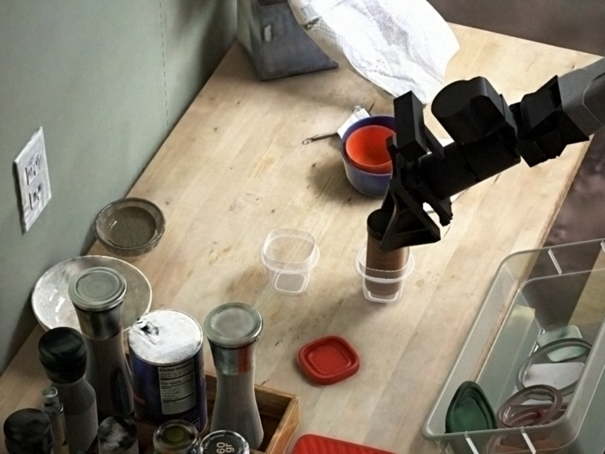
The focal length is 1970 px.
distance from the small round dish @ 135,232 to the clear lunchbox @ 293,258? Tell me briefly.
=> Looks like 0.21 m.
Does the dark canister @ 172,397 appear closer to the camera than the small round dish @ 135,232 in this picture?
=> Yes.
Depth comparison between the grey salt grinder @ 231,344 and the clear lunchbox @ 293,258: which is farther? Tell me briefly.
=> The clear lunchbox.
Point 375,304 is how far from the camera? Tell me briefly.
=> 2.46 m or so.
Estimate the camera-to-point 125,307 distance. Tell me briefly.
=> I'd estimate 2.44 m.
